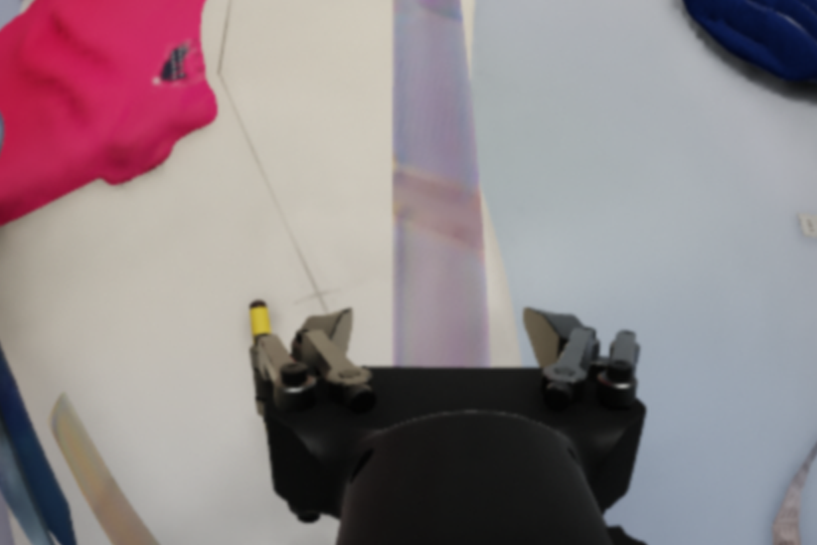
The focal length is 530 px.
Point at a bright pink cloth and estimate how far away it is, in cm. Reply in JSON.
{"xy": [129, 53], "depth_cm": 35.2}
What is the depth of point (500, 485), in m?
0.070
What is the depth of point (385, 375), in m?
0.139
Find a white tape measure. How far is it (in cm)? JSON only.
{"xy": [785, 541], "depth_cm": 22.7}
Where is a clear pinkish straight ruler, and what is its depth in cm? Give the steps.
Position in the image: (425, 65)
Edges: (392, 162), (476, 162)
Size in pixels = 476 - 392 = 84 px
Actual size ≈ 5.1 cm
Depth = focal length · actual size / size in pixels = 530 · 5.1 / 84 = 32.2 cm
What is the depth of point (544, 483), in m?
0.072
